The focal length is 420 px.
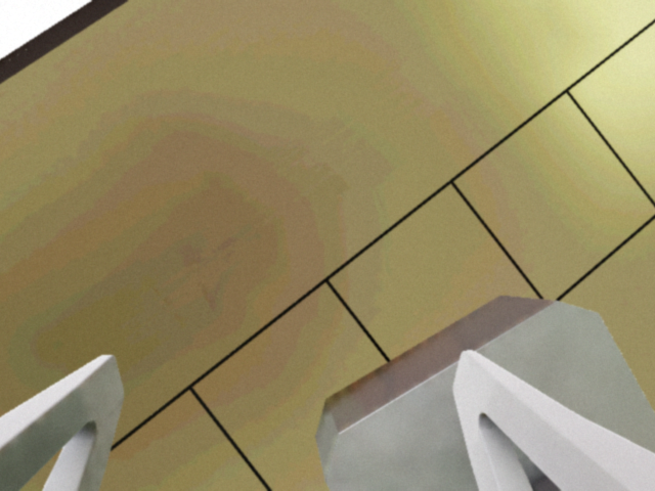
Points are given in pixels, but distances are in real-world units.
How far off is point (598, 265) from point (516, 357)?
475 millimetres

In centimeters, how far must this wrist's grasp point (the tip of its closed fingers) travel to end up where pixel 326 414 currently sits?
86.0

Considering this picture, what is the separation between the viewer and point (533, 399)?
0.266 feet

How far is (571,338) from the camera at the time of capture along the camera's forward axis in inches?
32.29

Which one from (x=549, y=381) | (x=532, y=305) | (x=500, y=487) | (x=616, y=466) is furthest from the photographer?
(x=532, y=305)

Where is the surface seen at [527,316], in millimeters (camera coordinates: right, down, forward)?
(382, 137, 823)

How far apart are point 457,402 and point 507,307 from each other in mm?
896

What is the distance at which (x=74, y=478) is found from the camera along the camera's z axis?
85 mm

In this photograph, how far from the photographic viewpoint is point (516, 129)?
1100 mm

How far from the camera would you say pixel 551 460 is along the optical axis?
0.238ft

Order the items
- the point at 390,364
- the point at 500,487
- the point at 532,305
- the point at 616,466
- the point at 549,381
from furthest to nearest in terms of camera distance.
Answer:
the point at 390,364, the point at 532,305, the point at 549,381, the point at 500,487, the point at 616,466

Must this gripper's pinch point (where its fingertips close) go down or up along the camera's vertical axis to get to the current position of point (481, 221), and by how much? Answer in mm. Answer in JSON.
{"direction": "up", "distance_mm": 92}

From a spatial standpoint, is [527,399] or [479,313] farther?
[479,313]

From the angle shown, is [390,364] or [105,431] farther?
[390,364]

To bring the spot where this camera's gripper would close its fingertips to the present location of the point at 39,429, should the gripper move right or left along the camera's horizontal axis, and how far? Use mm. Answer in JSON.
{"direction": "left", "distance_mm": 40}

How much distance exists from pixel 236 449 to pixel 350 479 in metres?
0.333

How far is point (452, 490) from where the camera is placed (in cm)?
77.5

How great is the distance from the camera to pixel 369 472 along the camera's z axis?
2.494 ft

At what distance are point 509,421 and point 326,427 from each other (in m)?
0.852

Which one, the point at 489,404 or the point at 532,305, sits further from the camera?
the point at 532,305

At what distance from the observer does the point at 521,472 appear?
0.303 feet

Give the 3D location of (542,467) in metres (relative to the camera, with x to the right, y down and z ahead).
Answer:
(0.037, 0.039, 0.075)

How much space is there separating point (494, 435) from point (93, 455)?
0.089 metres

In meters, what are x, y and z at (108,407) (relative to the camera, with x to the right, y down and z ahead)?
(-0.051, 0.038, 0.097)

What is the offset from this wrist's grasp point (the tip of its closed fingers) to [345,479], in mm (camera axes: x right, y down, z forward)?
(40, 384, 647)

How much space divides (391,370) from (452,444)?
0.191 m

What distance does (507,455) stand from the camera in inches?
3.72
